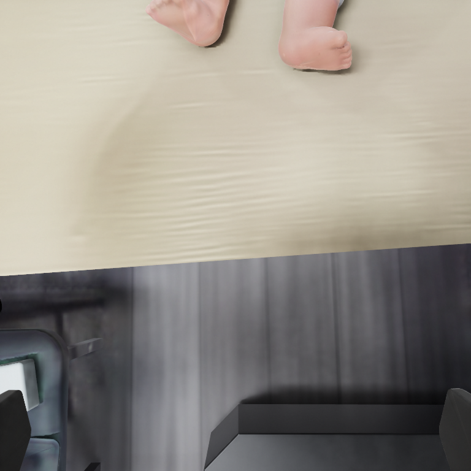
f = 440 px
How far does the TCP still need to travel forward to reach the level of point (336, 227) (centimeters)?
Approx. 23.4 cm.
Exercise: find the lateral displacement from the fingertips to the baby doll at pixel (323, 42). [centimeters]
Right by 6.0 cm.
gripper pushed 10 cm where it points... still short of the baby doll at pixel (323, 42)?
Yep.
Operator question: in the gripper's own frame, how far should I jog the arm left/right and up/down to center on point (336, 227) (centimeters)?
Right by 7.8 cm / down by 4.7 cm.
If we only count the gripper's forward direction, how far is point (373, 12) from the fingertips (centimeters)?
Approx. 32.4 cm.
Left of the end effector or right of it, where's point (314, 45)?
Right.
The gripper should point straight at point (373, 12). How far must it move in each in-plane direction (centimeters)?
Right by 11.3 cm / up by 10.7 cm.
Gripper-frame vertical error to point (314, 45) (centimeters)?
Up by 8.2 cm.
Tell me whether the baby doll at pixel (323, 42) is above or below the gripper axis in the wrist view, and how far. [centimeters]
Up by 8.4 cm.
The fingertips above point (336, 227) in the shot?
Nope.
